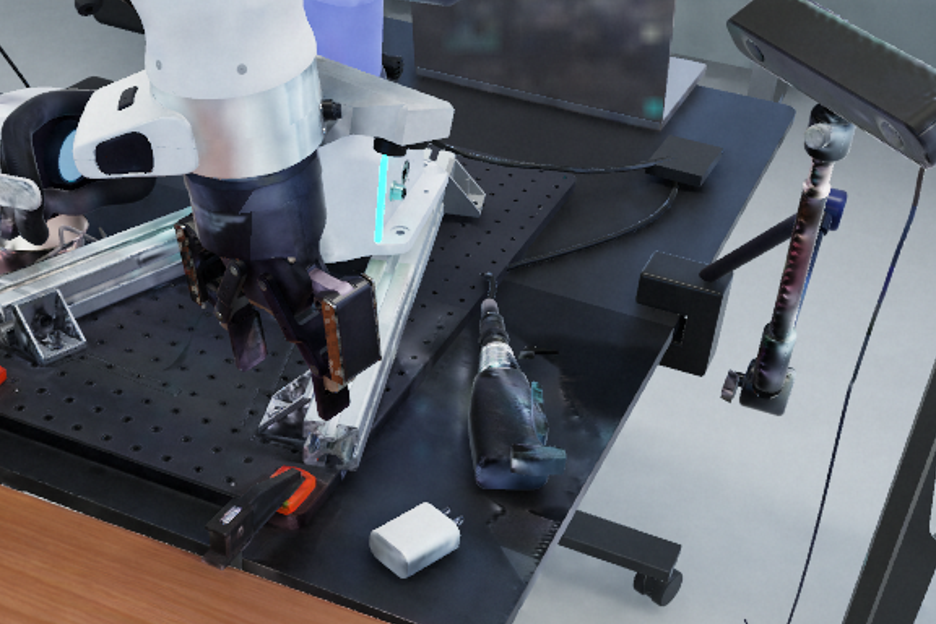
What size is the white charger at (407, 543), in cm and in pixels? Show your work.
Real size ≈ 5.4 cm
Opposite edges: (379, 560), (450, 519)
Size in pixels = √((450 − 379)² + (560 − 519)²) = 82 px
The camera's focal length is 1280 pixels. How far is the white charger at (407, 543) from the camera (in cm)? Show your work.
Depth = focal length × real size / size in pixels = 1280 × 5.4 / 82 = 84.3 cm
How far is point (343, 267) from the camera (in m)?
1.147
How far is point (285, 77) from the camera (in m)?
0.633
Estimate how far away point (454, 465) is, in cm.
94.5
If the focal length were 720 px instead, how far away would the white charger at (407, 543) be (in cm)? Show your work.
Depth = focal length × real size / size in pixels = 720 × 5.4 / 82 = 47.4 cm
